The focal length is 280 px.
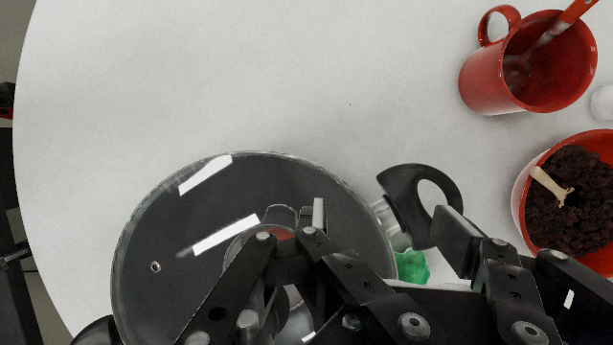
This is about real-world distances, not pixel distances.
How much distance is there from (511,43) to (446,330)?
358 mm

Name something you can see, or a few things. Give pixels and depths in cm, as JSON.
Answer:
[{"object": "spoon", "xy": [515, 72], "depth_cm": 30.7}, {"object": "red bowl", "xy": [586, 139], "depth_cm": 30.3}]

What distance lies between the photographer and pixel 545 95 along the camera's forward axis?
29.4 centimetres

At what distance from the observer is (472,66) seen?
0.997ft

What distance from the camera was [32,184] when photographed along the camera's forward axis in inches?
13.54

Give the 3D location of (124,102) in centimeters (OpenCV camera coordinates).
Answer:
(-21.6, -8.3, 33.5)

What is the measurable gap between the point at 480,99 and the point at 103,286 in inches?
19.69

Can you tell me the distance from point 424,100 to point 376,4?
124 millimetres

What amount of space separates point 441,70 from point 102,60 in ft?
1.302

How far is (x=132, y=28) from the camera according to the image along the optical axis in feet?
1.070

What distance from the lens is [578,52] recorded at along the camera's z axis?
265 millimetres

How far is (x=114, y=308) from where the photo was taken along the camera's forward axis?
24.1cm

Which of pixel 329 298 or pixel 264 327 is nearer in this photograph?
pixel 329 298

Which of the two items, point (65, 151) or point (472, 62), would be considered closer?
point (472, 62)

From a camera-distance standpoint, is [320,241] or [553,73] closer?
[320,241]

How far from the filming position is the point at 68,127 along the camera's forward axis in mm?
337

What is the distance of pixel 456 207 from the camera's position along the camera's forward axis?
236mm

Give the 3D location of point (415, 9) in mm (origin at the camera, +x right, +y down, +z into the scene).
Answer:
(126, -189, 326)
